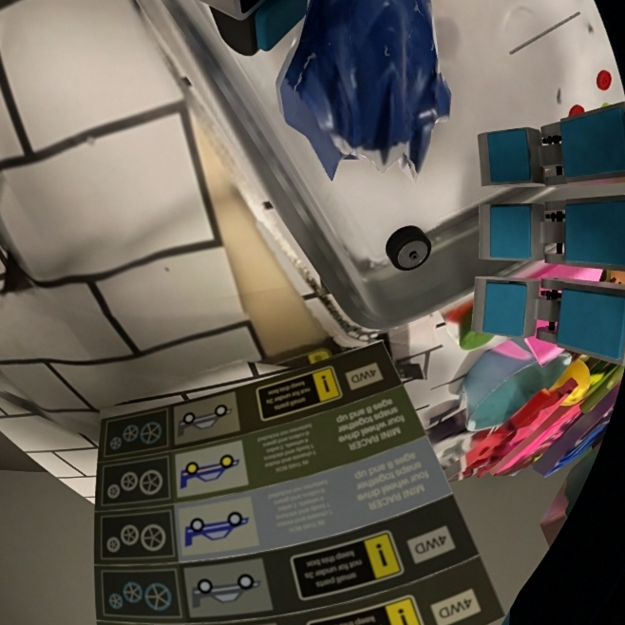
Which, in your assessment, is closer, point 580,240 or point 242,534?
point 580,240

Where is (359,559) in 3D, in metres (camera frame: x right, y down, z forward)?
(0.026, 0.136, 0.181)

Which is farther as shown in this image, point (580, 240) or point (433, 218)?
point (433, 218)

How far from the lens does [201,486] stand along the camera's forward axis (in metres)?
0.227

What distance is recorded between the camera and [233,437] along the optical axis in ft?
0.813

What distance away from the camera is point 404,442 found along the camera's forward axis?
0.730 feet

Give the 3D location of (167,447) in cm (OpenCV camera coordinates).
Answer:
(-10.0, 9.9, 25.0)

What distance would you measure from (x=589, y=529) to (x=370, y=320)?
180 mm

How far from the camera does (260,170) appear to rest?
126 millimetres

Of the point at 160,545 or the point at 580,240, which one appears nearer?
the point at 580,240

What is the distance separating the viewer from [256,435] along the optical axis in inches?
9.68

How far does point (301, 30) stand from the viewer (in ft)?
0.372

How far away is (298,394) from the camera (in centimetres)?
26.1

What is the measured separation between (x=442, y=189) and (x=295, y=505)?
7.75 inches

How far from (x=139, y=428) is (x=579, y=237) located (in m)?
0.294

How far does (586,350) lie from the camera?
0.119 m

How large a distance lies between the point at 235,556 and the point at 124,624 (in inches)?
3.53

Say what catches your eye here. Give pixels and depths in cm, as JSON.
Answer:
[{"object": "blue car body shell", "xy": [387, 44], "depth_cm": 11.4}]
